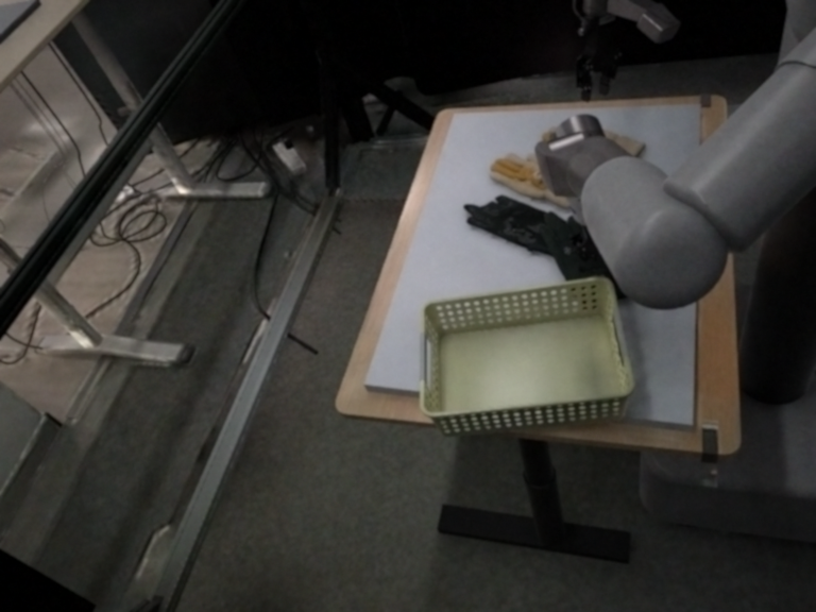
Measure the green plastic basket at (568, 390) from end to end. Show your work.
Real span ≈ 29.2 cm
Endpoints: (419, 367), (627, 347)
Span in pixels = √((627 - 419)² + (367 - 347)²) = 209 px
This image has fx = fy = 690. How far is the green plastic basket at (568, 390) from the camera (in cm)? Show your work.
Distance = focal length × real span / span in pixels = 690 × 29.2 / 209 = 96.4 cm
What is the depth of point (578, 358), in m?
1.032
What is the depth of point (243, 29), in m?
2.487
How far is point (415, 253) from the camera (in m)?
1.259
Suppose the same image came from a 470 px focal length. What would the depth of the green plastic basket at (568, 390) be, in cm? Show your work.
Distance = focal length × real span / span in pixels = 470 × 29.2 / 209 = 65.7 cm
